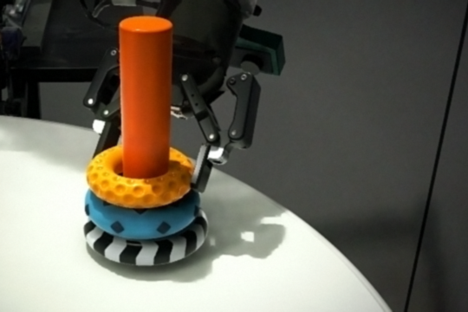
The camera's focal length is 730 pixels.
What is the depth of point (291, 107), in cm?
206.6
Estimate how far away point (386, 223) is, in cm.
197.2
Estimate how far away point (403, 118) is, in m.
1.84
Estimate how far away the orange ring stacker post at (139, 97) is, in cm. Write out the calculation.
True size ≈ 3.9 cm
Edge pixels: (120, 97), (170, 97)
Size in the image = 170 − 120 = 50 px
Depth = focal length × true size / size in the image = 730 × 3.9 / 50 = 56.9 cm
